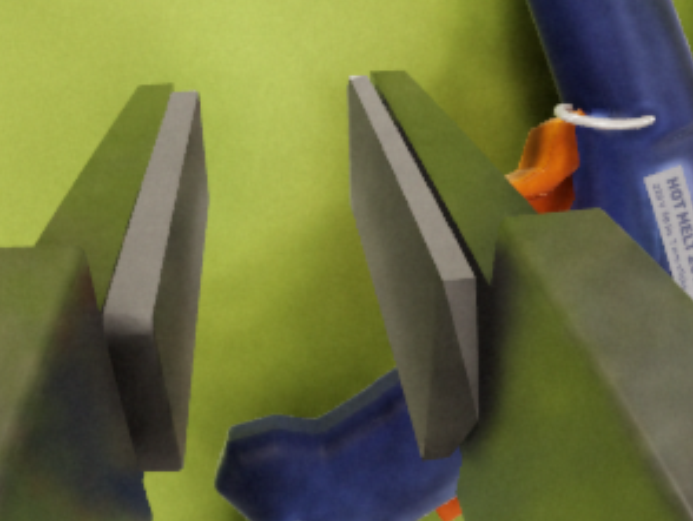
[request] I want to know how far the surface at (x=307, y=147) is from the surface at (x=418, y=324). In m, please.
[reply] About 0.080 metres
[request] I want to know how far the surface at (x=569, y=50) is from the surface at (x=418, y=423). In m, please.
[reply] About 0.087 metres
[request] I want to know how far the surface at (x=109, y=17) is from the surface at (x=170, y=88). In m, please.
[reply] About 0.053 metres
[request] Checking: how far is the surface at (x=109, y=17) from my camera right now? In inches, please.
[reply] About 4.4 inches
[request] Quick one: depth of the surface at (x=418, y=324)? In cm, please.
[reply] About 4.7 centimetres
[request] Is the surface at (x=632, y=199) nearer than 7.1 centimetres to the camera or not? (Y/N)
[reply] N
